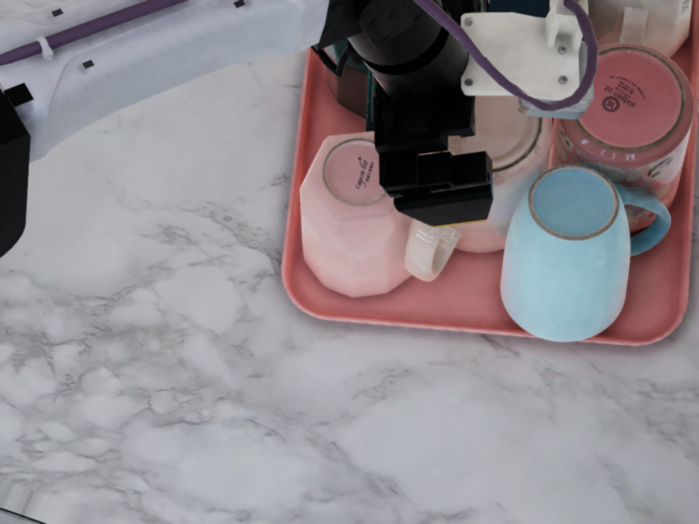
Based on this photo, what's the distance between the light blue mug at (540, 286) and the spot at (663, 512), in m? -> 0.17 m.
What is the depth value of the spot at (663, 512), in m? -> 1.50 m.
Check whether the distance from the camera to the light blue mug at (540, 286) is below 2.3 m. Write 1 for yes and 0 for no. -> 1
